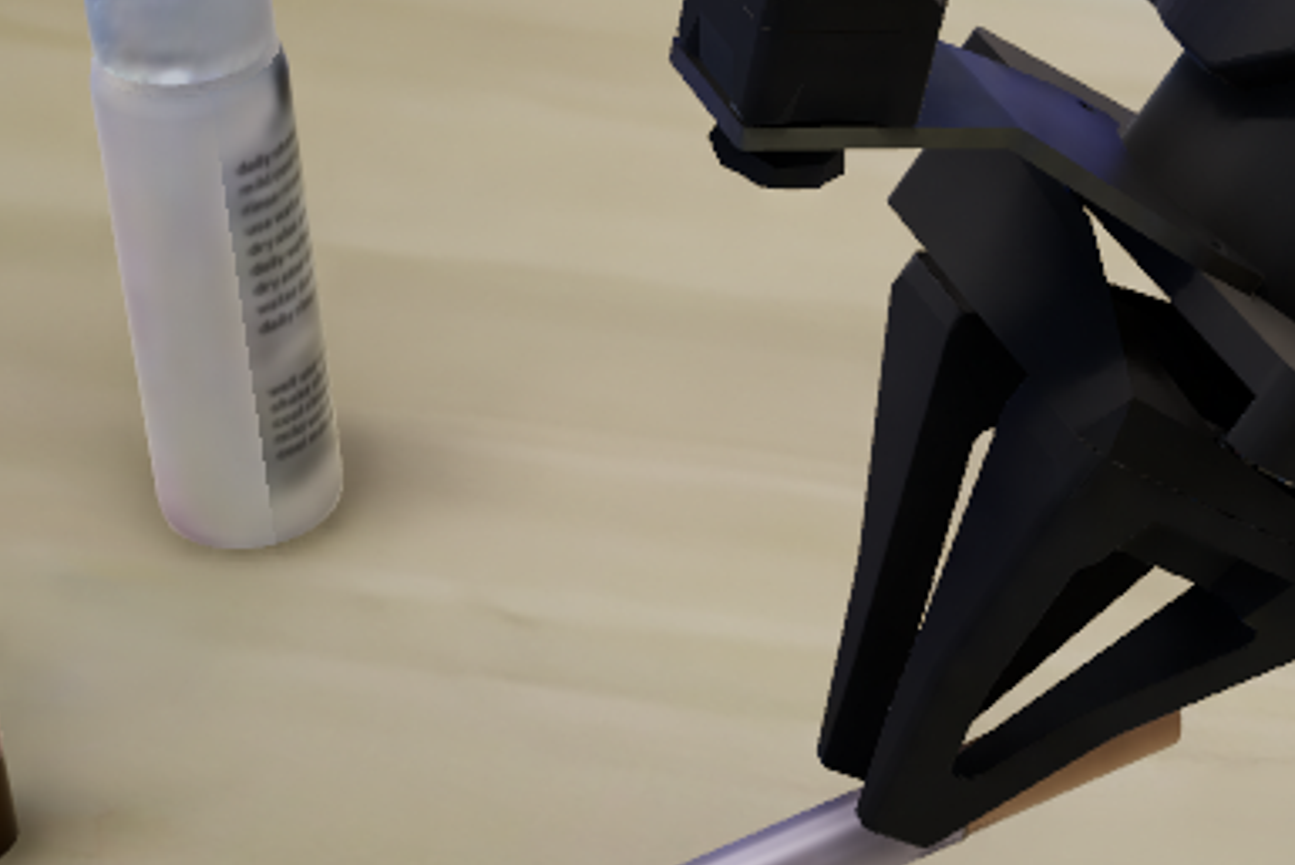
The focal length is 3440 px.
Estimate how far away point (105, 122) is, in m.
0.682
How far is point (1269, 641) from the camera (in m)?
0.497
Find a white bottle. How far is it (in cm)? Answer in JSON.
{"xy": [210, 365], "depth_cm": 70.7}
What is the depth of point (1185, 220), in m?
0.461
